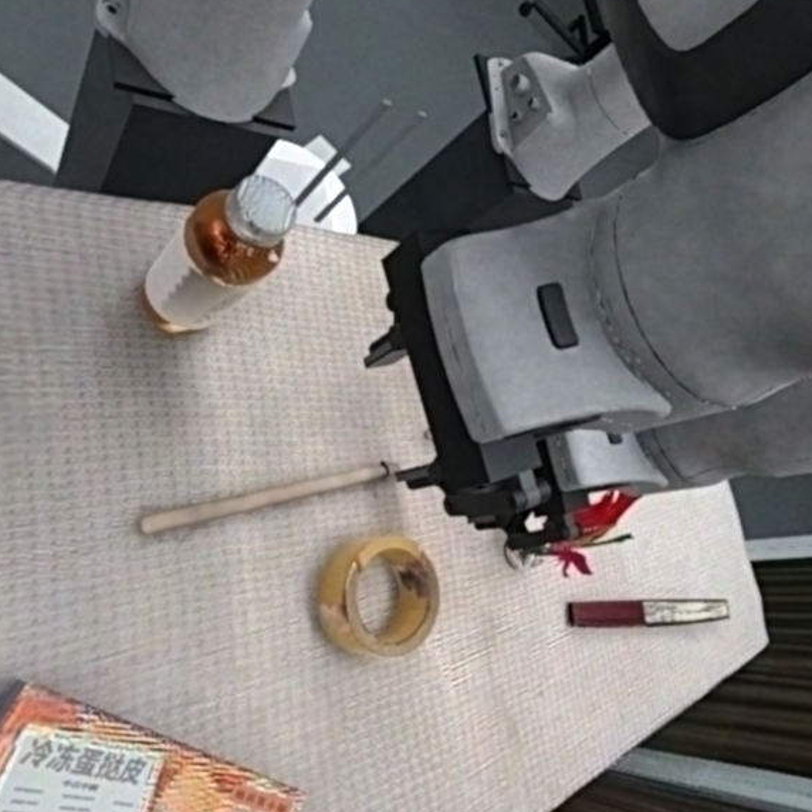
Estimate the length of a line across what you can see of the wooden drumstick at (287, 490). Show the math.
Physical size ~ 23.4 cm
Edge pixels: (137, 527), (398, 464)
Apparent size = sqrt((398 - 137)**2 + (527 - 464)**2) = 268 px
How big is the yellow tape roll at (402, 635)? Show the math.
Physical size ~ 10.7 cm
Edge pixels: (316, 596), (440, 596)
Apparent size = 440 - 316 = 124 px
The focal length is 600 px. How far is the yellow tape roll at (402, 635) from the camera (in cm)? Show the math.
Depth = focal length * physical size / apparent size = 600 * 10.7 / 124 = 51.8 cm
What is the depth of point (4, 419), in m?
0.40
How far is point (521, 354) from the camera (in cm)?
18.0
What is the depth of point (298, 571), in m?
0.50
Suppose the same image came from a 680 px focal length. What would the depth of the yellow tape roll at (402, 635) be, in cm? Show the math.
Depth = focal length * physical size / apparent size = 680 * 10.7 / 124 = 58.7 cm
